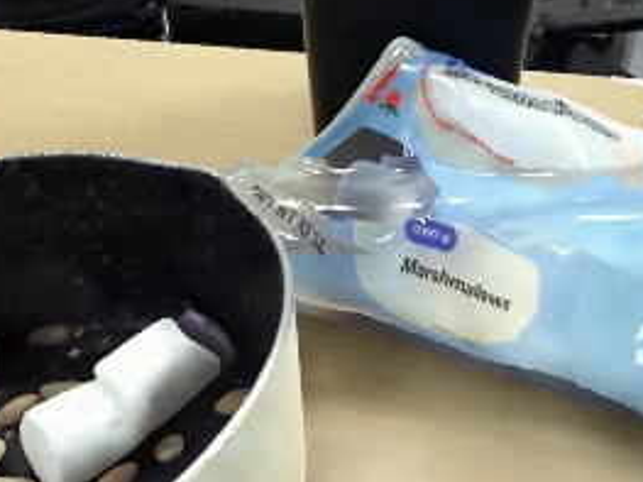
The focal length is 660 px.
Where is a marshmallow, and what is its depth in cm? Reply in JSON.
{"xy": [94, 417], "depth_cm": 19.5}
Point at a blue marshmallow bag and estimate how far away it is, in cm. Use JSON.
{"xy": [438, 206], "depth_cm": 22.8}
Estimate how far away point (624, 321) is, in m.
0.22
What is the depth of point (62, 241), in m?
0.24
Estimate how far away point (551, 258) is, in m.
0.22
